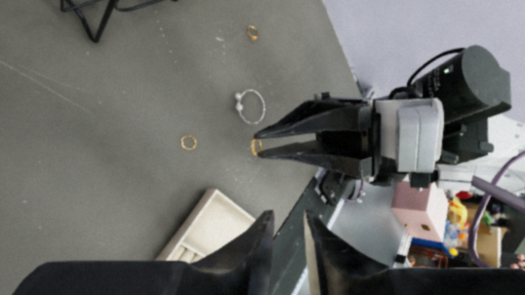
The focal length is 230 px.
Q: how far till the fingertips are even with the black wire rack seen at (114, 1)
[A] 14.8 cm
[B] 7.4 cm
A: A
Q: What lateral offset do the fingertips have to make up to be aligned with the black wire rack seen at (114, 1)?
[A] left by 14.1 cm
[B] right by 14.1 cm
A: A
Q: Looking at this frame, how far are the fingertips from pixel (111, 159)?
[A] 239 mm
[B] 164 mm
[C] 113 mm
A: A
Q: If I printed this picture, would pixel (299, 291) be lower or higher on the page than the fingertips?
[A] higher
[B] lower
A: B
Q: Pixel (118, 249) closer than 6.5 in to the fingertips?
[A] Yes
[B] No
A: B
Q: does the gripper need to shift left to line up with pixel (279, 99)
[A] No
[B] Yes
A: B
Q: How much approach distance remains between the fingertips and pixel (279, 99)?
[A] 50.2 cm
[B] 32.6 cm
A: B
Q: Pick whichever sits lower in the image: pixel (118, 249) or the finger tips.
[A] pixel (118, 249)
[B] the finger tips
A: A
